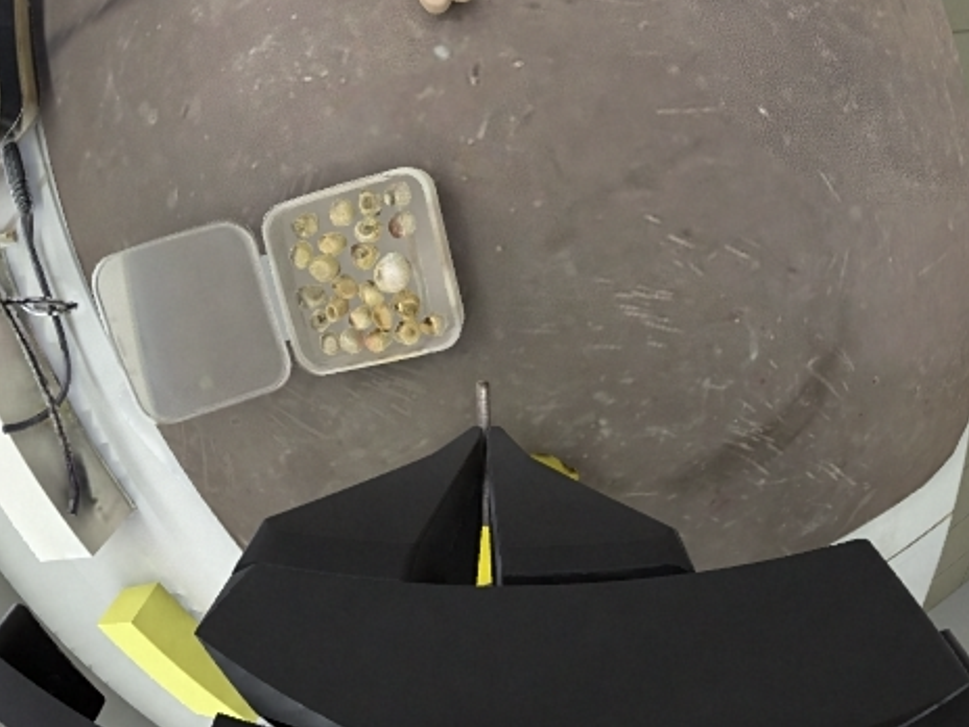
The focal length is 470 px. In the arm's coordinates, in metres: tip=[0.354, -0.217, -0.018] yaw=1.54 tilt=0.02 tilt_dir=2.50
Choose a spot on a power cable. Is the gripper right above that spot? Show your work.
Power cable: pixel (13, 147)
Where the gripper would land: (489, 370)
Error right in the image ≈ -0.234 m
Error up in the image ≈ 0.112 m
Image right, in the arm's axes = (cos(yaw), sin(yaw)) = (cos(1.54), sin(1.54)) = (0.031, 1.000)
Image up, in the arm's axes = (-sin(yaw), cos(yaw)) = (-1.000, 0.031)
Move = error right * image right + error up * image up = -0.234 * (0.031, 1.000) + 0.112 * (-1.000, 0.031) = (-0.119, -0.231) m
Target = tip + move = (0.354, -0.217) + (-0.119, -0.231) = (0.235, -0.448) m
Length of the move = sqrt((-0.119)^2 + (-0.231)^2) = 0.260 m
Lined up (within 0.02 m)? 0.260 >= 0.02, so no
